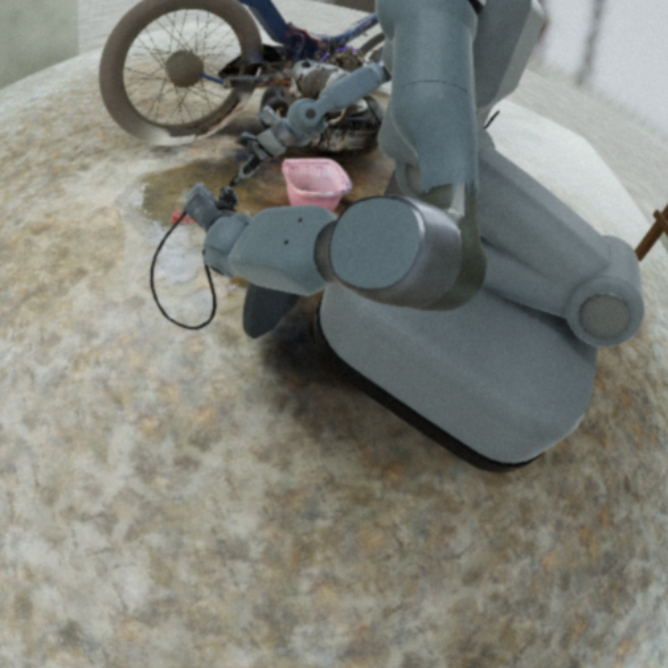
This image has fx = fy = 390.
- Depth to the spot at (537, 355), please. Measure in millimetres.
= 634
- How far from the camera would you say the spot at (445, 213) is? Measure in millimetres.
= 297
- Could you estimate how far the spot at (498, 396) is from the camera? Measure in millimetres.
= 592
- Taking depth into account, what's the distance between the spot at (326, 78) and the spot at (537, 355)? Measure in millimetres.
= 1156
